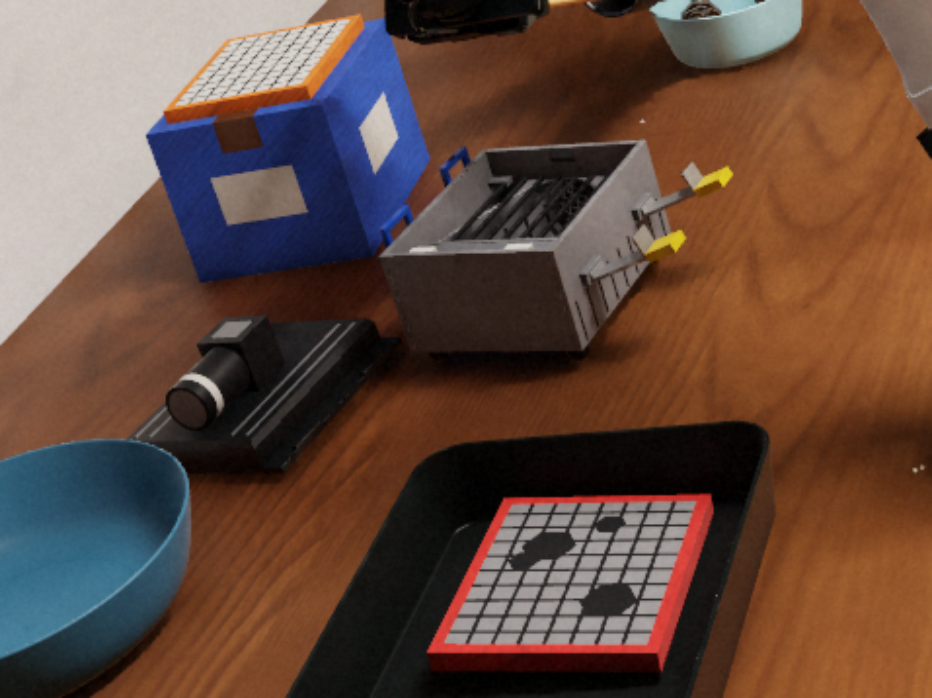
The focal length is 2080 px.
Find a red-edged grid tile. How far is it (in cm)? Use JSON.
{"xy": [546, 599], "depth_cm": 94.5}
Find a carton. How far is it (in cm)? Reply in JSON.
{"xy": [270, 221], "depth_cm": 140.4}
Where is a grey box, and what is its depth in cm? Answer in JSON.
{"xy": [492, 285], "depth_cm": 118.0}
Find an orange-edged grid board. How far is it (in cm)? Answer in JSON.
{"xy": [219, 86], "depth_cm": 141.6}
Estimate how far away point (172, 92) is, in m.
1.687
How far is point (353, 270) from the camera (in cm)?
139.0
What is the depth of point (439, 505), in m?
1.045
